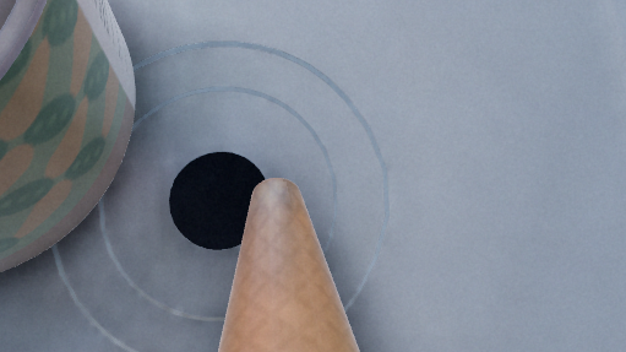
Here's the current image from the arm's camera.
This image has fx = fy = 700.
distance from the surface at [553, 332] to the toy ice cream cone located at [277, 323]: 2.2 inches
the toy ice cream cone located at [277, 323] vs the surface at [43, 335] farther: the surface at [43, 335]
camera-to-surface at [408, 196] distance: 4.9 inches
nearer the camera, the surface at [112, 49] or the surface at [316, 199]: the surface at [112, 49]
the surface at [352, 315] depth: 4.7 inches
